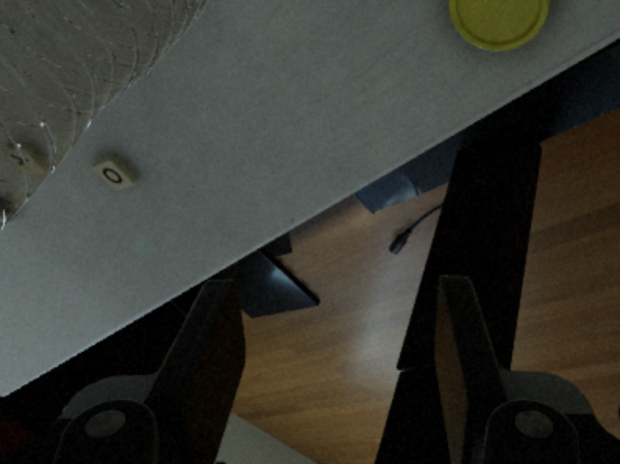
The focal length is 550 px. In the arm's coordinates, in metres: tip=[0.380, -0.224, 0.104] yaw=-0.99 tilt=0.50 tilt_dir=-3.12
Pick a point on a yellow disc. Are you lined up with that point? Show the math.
Yellow disc: at (495, 8)
Where the gripper would land: (450, 23)
Offset right in the picture ≈ 0.015 m
Offset up in the picture ≈ 0.010 m
Picture right, in the arm's axes = (cos(yaw), sin(yaw)) = (cos(-0.99), sin(-0.99)) = (0.549, -0.836)
Picture up, in the arm's axes = (-sin(yaw), cos(yaw)) = (0.836, 0.549)
Move = offset right · picture right + offset up · picture up = 0.015 · (0.549, -0.836) + 0.010 · (0.836, 0.549) = (0.017, -0.007) m
Goal = tip + move = (0.380, -0.224) + (0.017, -0.007) = (0.397, -0.231) m
Distance to move = √(0.017² + (-0.007)²) = 0.018 m
Lined up (within 0.02 m)? 0.018 < 0.02, so yes
